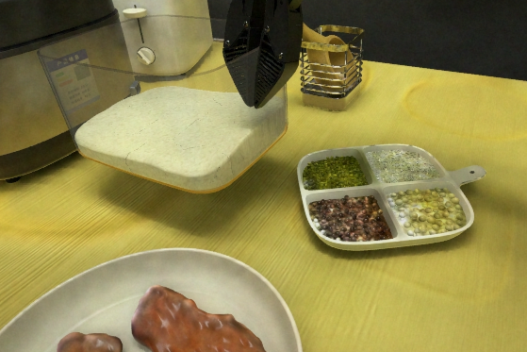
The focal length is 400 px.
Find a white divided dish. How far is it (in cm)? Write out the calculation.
Pixel: (450, 183)
Opposite edges: (302, 203), (460, 190)
Apparent span = sqrt((460 - 302)**2 + (203 - 190)**2) = 159 px
True span ~ 16.4 cm
Depth = focal length * true span / apparent span = 400 * 16.4 / 159 = 41.3 cm
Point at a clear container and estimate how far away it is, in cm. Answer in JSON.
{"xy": [130, 97], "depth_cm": 32.0}
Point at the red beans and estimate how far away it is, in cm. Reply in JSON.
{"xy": [337, 207], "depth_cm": 40.7}
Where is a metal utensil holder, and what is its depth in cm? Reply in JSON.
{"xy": [326, 99], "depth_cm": 60.8}
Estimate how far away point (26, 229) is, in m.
0.405
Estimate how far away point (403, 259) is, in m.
0.359
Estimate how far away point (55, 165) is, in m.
0.506
